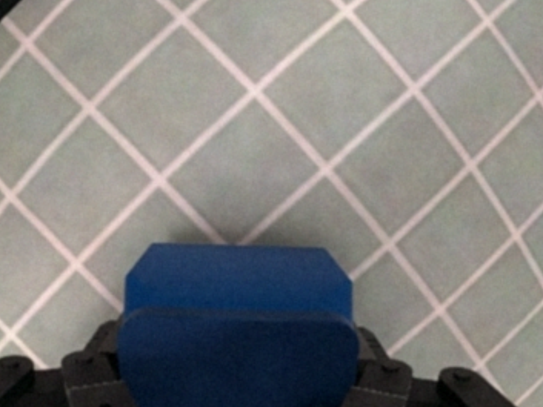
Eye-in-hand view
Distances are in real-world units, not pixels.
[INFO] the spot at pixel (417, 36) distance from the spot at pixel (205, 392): 0.145 meters
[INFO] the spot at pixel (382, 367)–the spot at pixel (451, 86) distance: 0.113 meters
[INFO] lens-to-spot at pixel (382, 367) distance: 0.106 meters
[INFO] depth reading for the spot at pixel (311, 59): 0.160 meters
